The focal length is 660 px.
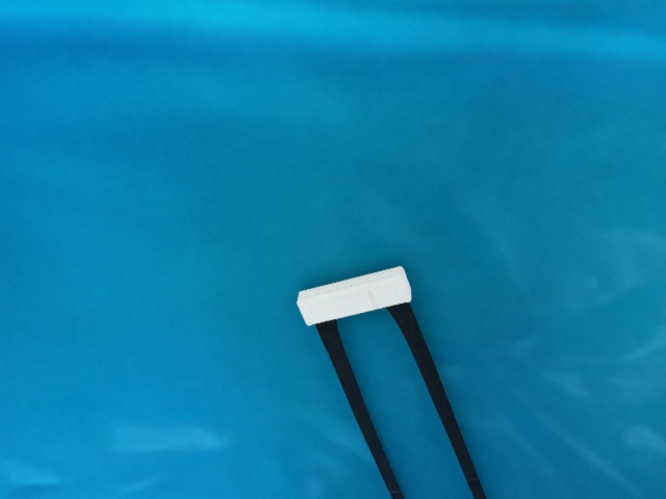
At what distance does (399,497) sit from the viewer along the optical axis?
0.709ft

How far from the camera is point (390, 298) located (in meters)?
0.173

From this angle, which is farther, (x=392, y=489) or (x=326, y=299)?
(x=392, y=489)

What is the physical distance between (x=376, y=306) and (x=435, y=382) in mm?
32

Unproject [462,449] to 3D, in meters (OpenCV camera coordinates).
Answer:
(0.039, 0.061, 0.202)

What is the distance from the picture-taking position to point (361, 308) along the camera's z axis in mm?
174

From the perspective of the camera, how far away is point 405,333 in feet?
0.594

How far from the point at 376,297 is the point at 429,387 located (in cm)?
3.6

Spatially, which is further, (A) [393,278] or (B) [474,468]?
(B) [474,468]

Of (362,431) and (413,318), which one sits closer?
(413,318)

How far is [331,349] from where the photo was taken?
0.186 meters

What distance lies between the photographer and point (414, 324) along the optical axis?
0.588 feet

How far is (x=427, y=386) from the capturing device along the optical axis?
19.0cm

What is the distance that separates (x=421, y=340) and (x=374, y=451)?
46 millimetres

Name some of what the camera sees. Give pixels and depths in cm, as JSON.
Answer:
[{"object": "black cable harness", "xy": [332, 338], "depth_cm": 18.4}]

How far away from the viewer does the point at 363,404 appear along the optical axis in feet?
0.643

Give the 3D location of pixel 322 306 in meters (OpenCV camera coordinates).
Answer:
(-0.003, 0.015, 0.176)
